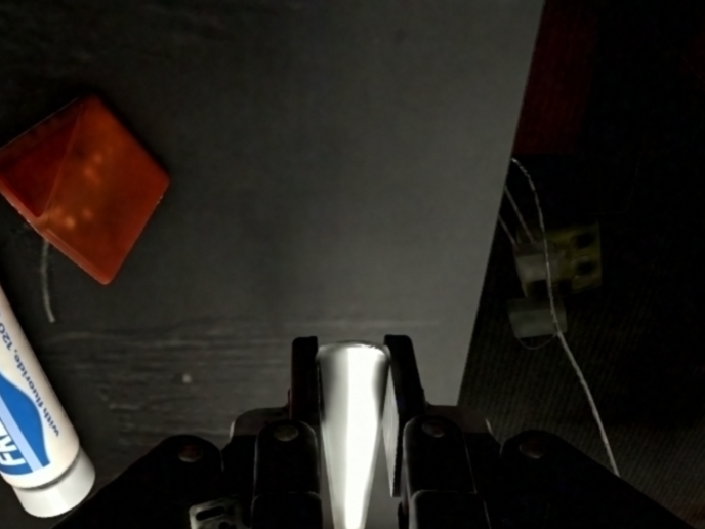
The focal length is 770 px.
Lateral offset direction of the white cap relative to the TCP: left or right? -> left
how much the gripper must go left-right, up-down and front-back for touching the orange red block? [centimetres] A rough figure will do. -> left 9, up 3, forward 6
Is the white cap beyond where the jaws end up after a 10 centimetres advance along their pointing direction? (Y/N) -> N
